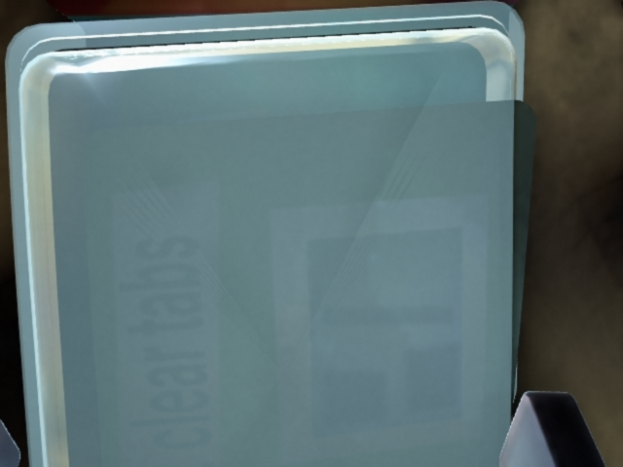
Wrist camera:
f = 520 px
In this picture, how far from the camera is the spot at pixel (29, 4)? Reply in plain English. I'd estimate 10.5 cm.
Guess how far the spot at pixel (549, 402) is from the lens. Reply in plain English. It's 7.8 cm away.
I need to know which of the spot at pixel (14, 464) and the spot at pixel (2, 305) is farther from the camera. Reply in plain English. The spot at pixel (2, 305), it's more distant.
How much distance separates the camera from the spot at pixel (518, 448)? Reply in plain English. The camera is 8.3 cm from the spot at pixel (518, 448).
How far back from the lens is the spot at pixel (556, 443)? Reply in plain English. About 7.3 cm.
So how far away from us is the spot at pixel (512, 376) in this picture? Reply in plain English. Somewhere near 9.2 cm.
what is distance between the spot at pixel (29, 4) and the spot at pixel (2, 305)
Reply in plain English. Looks like 6.4 cm.
